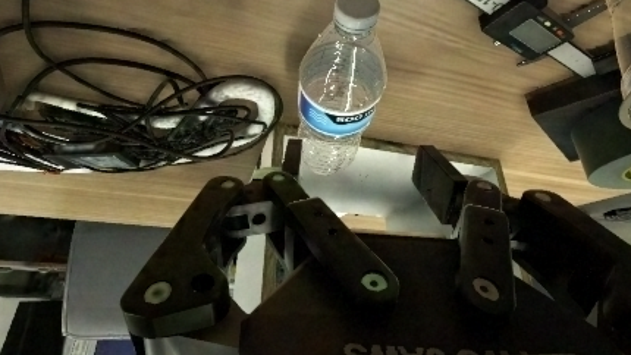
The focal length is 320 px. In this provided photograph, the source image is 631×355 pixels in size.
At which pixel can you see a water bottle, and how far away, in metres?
(326, 104), 0.218 metres

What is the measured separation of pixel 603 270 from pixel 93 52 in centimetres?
33.9

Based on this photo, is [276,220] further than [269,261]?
No

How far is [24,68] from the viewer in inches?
10.66

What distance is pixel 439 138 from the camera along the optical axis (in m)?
0.396

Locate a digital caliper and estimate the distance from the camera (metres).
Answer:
(545, 34), 0.221 metres

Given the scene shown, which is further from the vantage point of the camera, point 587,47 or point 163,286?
point 587,47

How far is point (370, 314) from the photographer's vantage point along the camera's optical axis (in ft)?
0.239

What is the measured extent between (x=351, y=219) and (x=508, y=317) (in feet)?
2.365

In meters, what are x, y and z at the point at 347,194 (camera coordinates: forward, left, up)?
(0.557, -0.051, -0.026)

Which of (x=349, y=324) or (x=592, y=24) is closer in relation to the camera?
(x=349, y=324)

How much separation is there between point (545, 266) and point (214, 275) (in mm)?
116

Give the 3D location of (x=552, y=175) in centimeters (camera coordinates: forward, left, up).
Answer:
(50.4, -35.4, 0.7)

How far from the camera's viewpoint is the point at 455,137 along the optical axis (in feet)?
1.286

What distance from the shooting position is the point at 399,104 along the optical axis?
32.7cm

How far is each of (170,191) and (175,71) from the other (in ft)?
1.272

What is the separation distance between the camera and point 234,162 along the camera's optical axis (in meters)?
0.471

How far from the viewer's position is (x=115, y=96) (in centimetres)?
30.5

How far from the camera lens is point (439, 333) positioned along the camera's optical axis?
0.073 m

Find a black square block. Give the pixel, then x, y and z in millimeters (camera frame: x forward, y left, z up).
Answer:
(551, 116), at (299, -212, 57)
